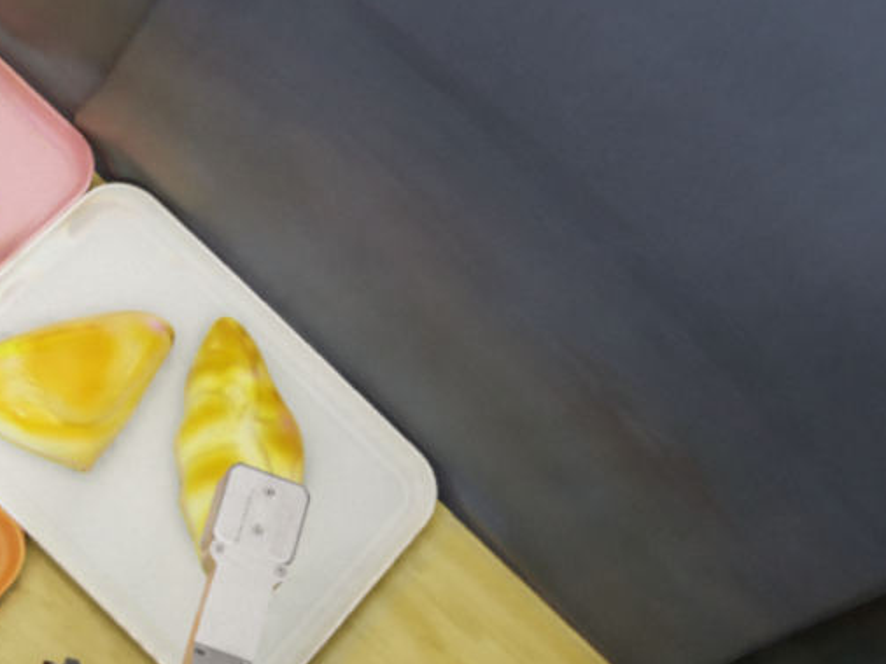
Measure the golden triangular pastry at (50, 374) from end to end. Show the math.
Physical size: about 8.9 cm
Opposite edges: (11, 443), (84, 315)
Size in the image = sqrt((84 - 11)^2 + (443 - 315)^2) = 147 px
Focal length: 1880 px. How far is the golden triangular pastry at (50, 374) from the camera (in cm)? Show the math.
Depth = focal length * physical size / size in the image = 1880 * 8.9 / 147 = 113.8 cm
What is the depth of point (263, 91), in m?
1.024
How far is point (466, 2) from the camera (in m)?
0.856
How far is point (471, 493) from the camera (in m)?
1.213
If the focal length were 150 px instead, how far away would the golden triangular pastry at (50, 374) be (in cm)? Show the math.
Depth = focal length * physical size / size in the image = 150 * 8.9 / 147 = 9.1 cm
